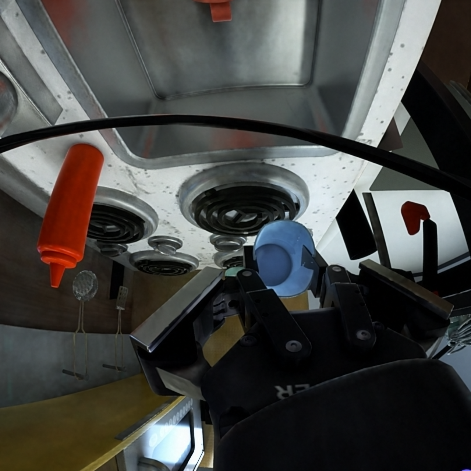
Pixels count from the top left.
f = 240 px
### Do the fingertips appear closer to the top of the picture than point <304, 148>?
No.

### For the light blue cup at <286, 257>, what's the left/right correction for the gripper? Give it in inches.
right by 0.6

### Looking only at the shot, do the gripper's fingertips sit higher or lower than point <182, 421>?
Higher.

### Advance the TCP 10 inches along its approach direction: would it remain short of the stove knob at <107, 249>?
No.

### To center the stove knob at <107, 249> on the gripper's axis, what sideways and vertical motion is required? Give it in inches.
left by 9.1, down by 2.9

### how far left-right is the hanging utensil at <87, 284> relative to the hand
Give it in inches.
left by 8.9

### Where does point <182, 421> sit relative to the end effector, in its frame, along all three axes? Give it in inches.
left by 4.7, down by 13.1, forward by 1.3

